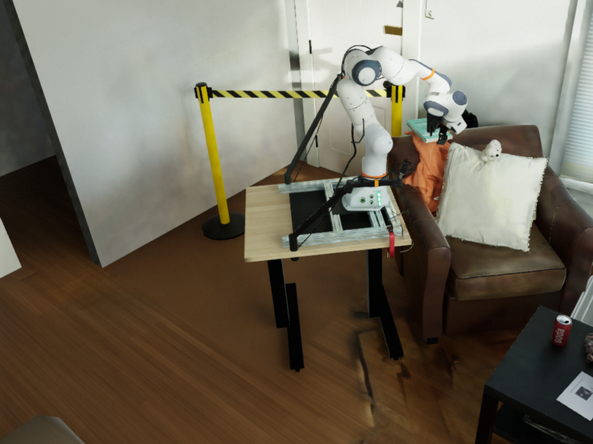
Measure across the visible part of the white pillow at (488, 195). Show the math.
Actual size ~ 46.7 cm
Edge pixels: (442, 187), (536, 205)
Apparent size = sqrt((536 - 442)**2 + (205 - 187)**2) = 96 px
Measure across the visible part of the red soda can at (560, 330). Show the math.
Actual size ~ 12.9 cm
Edge pixels: (557, 345), (565, 315)
Apparent size = sqrt((565 - 557)**2 + (345 - 315)**2) = 31 px
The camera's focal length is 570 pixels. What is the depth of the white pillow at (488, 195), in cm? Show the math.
Depth = focal length * actual size / apparent size = 570 * 46.7 / 96 = 277.3 cm
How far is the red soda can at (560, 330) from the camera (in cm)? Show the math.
Depth = focal length * actual size / apparent size = 570 * 12.9 / 31 = 237.2 cm
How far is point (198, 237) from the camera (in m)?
3.955
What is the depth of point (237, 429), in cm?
262.4
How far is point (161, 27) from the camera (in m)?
3.474
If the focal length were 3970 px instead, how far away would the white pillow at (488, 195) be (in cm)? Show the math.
Depth = focal length * actual size / apparent size = 3970 * 46.7 / 96 = 1931.2 cm
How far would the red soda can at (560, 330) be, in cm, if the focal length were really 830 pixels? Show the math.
Depth = focal length * actual size / apparent size = 830 * 12.9 / 31 = 345.4 cm
